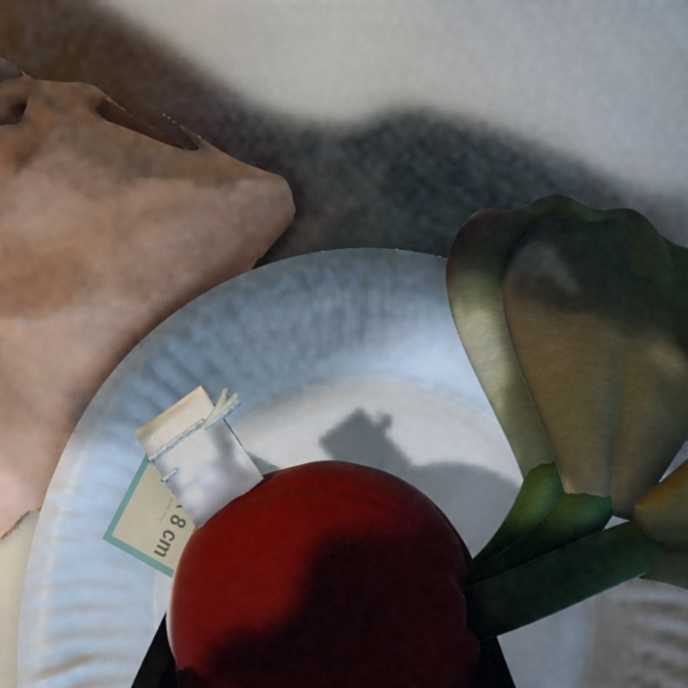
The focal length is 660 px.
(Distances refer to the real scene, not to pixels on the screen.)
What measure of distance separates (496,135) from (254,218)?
0.327ft

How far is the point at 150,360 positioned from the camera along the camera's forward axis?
233 mm

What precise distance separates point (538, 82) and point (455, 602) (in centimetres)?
20.7

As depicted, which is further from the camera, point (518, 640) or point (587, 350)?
point (518, 640)

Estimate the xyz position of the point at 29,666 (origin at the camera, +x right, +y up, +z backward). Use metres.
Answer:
(-0.105, -0.108, -0.219)

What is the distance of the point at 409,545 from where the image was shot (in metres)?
0.132

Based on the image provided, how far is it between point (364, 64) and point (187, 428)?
0.187 meters

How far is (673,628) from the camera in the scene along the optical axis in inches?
7.69

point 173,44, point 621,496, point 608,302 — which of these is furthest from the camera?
point 173,44

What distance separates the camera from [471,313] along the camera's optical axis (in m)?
0.176

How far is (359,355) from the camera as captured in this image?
9.36 inches

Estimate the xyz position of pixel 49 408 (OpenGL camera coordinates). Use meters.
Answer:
(-0.110, -0.024, -0.246)

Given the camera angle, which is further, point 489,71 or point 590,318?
point 489,71

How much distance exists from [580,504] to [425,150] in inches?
6.37

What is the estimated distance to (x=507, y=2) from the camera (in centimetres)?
26.9

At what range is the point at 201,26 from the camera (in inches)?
11.48

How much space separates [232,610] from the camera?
12.3 cm
